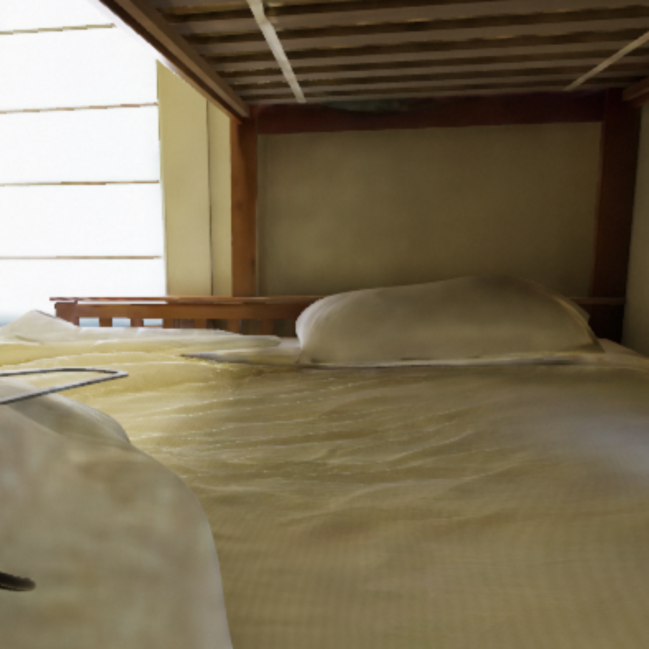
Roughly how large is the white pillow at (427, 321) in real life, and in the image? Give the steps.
Physical span ~ 66.9 cm
Endpoints: (295, 330), (584, 311)
Apparent span = sqrt((584 - 295)**2 + (330 - 311)**2) = 290 px
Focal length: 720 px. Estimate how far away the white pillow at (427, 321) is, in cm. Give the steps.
Distance = focal length * physical span / apparent span = 720 * 66.9 / 290 = 166.1 cm
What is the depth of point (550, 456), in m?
1.012
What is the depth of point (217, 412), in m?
1.316
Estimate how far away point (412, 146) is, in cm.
208.2
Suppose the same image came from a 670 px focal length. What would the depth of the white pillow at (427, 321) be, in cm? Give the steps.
Distance = focal length * physical span / apparent span = 670 * 66.9 / 290 = 154.6 cm
